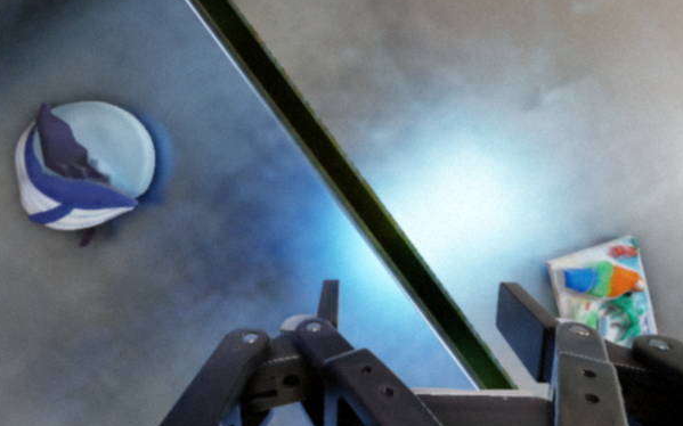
Distance between the whale magnet at (65, 174) and the spot at (144, 136) please
(Unit: cm)
About 4.4 cm.
Distance between the spot at (128, 202) and the spot at (536, 0) please
(Unit: cm)
About 22.8 cm.
Distance between the spot at (528, 326) and the spot at (200, 270) please
(Unit: cm)
About 15.7 cm.
Distance between the spot at (124, 104) and the spot at (679, 308) please
(Unit: cm)
About 31.7 cm.
